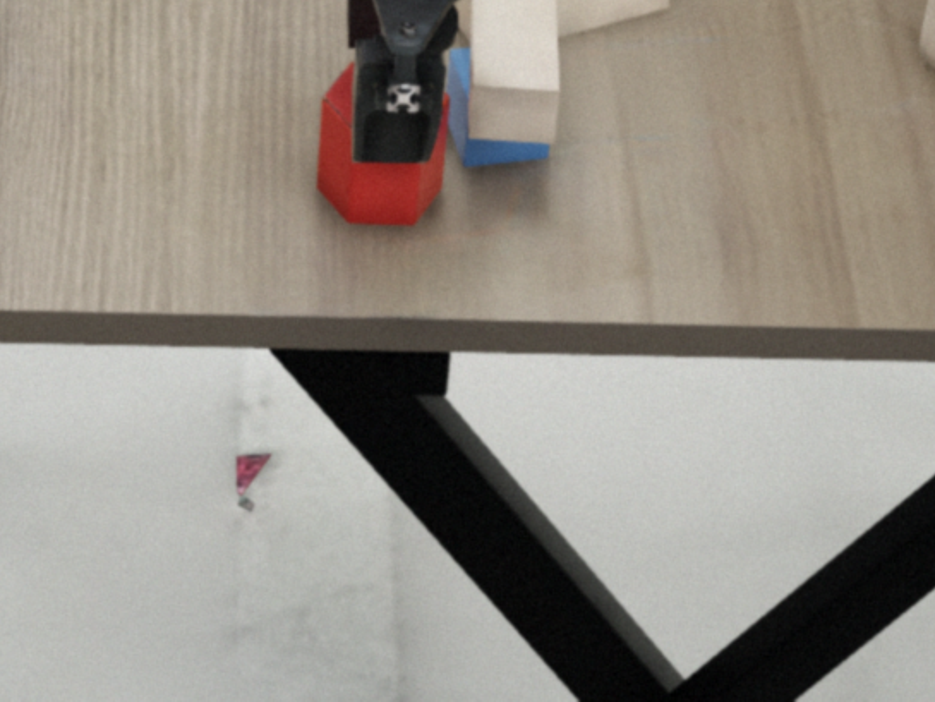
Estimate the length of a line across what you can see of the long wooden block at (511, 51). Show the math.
True size: about 2.9 cm
Endpoints: (470, 51), (557, 51)
Size in pixels = 557 - 470 = 87 px
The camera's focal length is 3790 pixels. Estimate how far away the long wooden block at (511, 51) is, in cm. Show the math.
Distance from the camera = focal length * true size / size in pixels = 3790 * 2.9 / 87 = 126.3 cm
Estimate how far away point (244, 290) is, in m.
1.230
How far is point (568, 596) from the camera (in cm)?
131.9
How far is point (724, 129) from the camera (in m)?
1.309
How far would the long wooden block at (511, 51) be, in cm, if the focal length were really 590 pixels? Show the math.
Distance from the camera = focal length * true size / size in pixels = 590 * 2.9 / 87 = 19.7 cm
